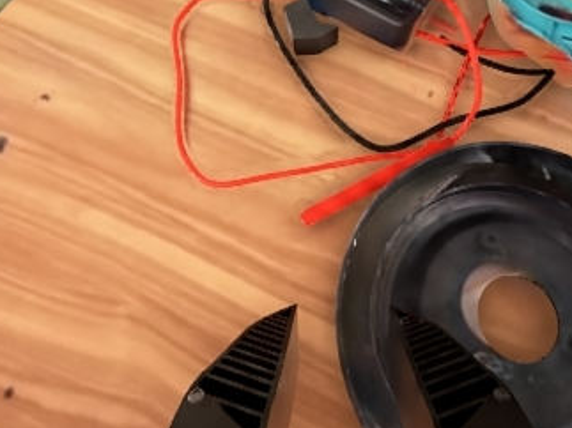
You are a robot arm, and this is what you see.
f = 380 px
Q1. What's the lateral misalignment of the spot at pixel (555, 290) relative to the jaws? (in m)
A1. 0.092 metres right.

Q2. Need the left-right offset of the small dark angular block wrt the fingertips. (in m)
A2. 0.011 metres left.

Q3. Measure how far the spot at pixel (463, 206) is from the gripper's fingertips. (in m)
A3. 0.088 metres.

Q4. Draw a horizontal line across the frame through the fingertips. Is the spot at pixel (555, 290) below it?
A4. No.

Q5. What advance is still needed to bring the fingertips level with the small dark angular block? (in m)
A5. 0.102 metres.

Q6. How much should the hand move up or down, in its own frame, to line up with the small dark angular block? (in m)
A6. 0.116 metres up.

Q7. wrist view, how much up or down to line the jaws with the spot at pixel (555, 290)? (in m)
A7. 0.004 metres up.

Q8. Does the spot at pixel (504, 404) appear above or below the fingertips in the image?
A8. Below.

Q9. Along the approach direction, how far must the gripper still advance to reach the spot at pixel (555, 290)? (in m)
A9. 0.024 metres.

